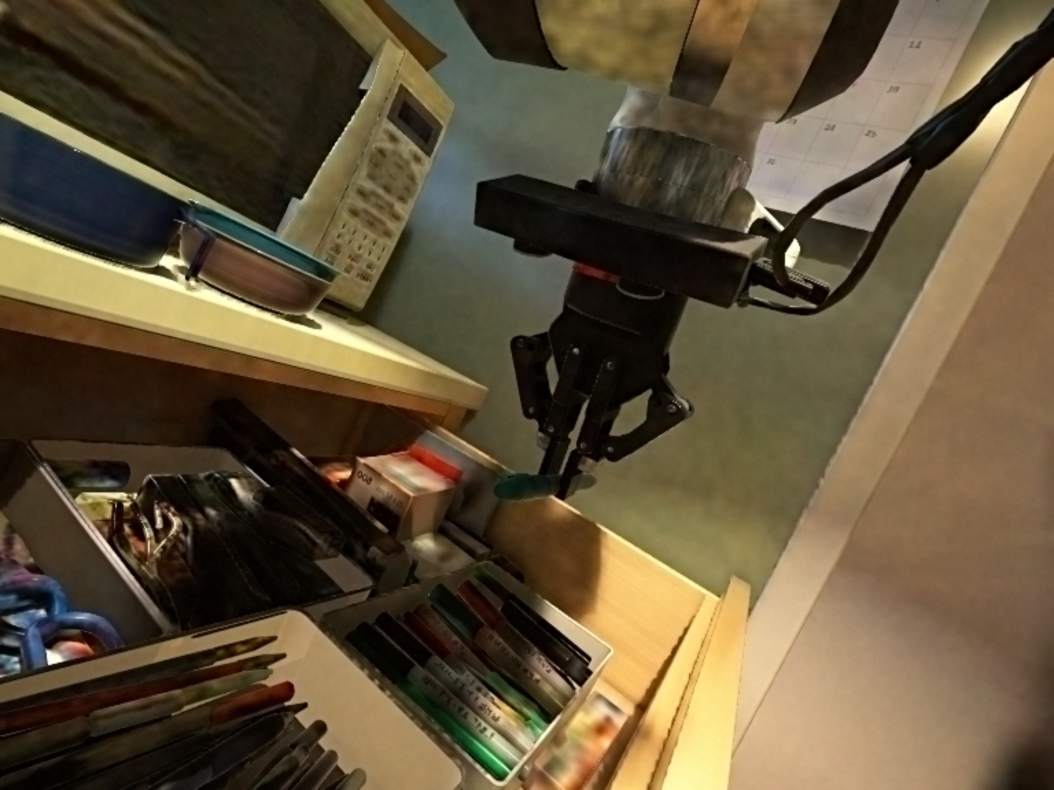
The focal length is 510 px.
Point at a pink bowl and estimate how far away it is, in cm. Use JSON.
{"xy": [301, 288], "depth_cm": 39.2}
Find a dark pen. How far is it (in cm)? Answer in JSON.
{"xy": [137, 674], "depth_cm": 23.8}
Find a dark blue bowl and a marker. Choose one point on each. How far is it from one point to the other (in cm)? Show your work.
Dark blue bowl: pixel (140, 225), depth ≈ 29.1 cm
Marker: pixel (394, 657), depth ≈ 32.9 cm
Difference across the image ≈ 30.1 cm
Depth difference = 32.9 - 29.1 = 3.8 cm
Straight-line distance = √(difference across the image² + depth difference²) = √(30.1² + 3.8²) = 30.3 cm
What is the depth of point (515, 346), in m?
0.355
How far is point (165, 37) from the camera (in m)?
0.385
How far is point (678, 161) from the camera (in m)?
0.262
